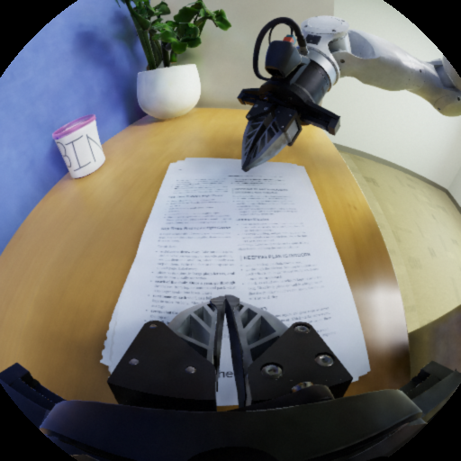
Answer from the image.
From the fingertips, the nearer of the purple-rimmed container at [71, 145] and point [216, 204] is point [216, 204].
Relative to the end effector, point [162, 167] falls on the left.
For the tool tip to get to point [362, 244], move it 15.9 cm to the right, 2.8 cm up and 6.7 cm forward.
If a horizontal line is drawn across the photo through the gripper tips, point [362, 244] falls above it.
